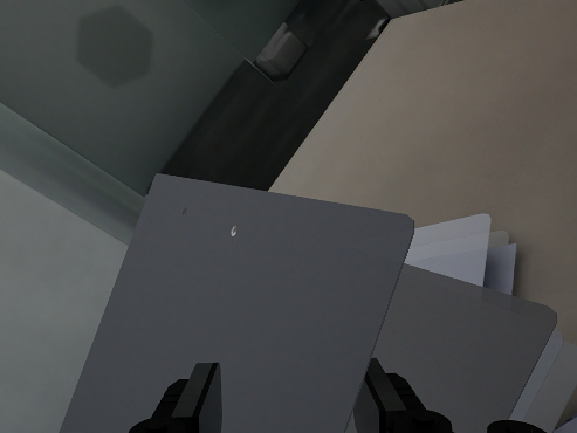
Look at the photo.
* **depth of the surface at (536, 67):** 0.312 m
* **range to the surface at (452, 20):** 0.427 m
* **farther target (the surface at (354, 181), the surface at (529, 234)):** The surface at (354, 181)
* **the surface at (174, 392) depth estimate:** 0.135 m
